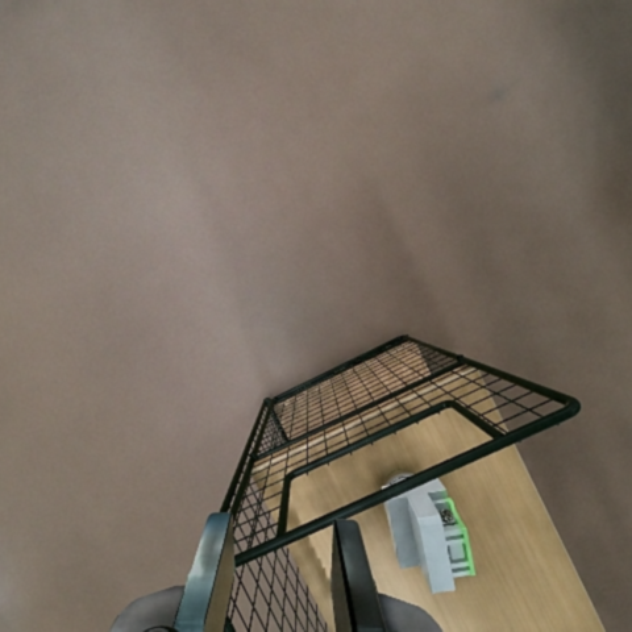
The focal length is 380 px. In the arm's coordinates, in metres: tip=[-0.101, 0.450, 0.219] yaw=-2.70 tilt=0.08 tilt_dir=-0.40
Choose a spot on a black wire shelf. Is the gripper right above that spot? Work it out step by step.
Black wire shelf: pixel (441, 425)
Going straight down, the gripper lands at: (295, 366)
Gap right in the picture ≈ 0.090 m
Gap up in the picture ≈ -0.006 m
Picture right, in the arm's axes = (cos(yaw), sin(yaw)) = (cos(-2.70), sin(-2.70)) = (-0.904, -0.427)
Picture up, in the arm's axes = (-sin(yaw), cos(yaw)) = (0.427, -0.904)
Move = gap right * picture right + gap up * picture up = 0.090 * (-0.904, -0.427) + (-0.006) * (0.427, -0.904) = (-0.084, -0.033) m
Goal = tip + move = (-0.101, 0.450) + (-0.084, -0.033) = (-0.185, 0.417) m
Length of the move = sqrt((-0.084)^2 + (-0.033)^2) = 0.090 m
Lined up (within 0.02 m)? 0.090 >= 0.02, so no
